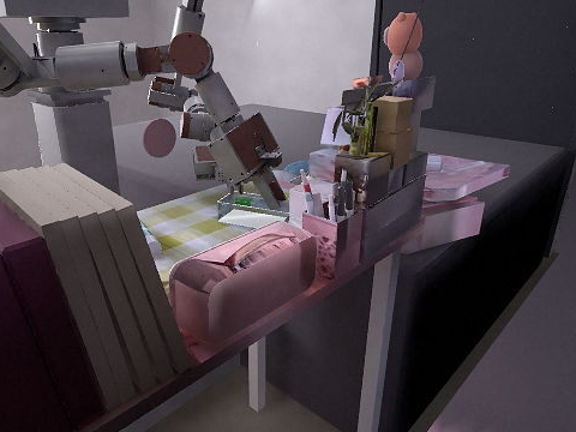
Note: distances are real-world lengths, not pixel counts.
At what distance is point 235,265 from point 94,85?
0.437 metres

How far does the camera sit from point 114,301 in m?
0.413

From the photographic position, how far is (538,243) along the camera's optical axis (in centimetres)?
203.5

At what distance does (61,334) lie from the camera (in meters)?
0.380

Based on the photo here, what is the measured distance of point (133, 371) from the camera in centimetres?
46.4

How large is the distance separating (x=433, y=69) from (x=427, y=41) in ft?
0.479

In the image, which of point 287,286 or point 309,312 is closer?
point 287,286

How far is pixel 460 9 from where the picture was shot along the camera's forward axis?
234.1 centimetres

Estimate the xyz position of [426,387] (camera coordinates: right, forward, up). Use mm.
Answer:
(383, 1311, -475)

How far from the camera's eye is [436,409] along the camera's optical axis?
140.3 centimetres

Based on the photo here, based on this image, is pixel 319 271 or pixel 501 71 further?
pixel 501 71

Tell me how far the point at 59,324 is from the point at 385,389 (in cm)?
93.5

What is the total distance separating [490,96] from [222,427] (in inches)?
78.63

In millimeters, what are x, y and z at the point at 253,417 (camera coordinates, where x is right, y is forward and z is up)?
(-101, 1341, -588)

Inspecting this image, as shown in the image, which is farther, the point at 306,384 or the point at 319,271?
the point at 306,384

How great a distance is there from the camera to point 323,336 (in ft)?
4.021

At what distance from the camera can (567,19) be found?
2.090 meters
